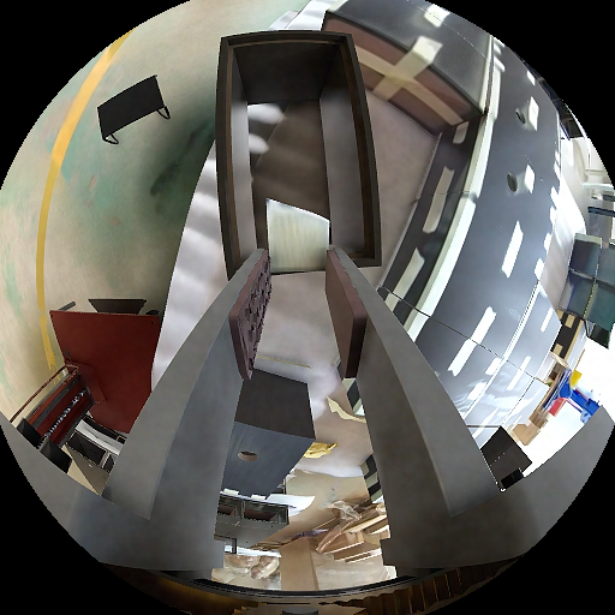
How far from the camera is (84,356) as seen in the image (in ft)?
1.683

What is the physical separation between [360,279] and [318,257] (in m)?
0.036

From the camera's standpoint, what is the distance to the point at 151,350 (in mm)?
533

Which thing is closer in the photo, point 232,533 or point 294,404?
point 294,404

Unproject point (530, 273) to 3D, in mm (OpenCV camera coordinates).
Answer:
(318, -49, 209)

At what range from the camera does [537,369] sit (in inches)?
11.43

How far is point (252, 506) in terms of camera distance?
0.757 metres

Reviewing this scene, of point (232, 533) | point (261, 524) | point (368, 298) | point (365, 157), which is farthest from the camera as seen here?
point (232, 533)

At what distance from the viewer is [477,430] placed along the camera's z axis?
1.017 feet

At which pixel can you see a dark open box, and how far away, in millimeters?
[356, 189], 156 millimeters

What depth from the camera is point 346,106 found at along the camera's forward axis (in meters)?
0.131

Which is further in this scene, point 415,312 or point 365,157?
point 415,312

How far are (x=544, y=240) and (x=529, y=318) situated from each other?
4.93 inches

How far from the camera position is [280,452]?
244 millimetres

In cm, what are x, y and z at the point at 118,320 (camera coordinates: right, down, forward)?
(-54.2, 3.6, 49.1)

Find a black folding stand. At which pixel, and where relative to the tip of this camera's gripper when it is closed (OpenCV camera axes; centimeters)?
(157, 103), offset (-40.6, -54.2, 24.3)

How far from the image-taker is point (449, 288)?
7.79 inches

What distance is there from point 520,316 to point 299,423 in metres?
0.351

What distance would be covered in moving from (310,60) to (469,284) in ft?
0.916
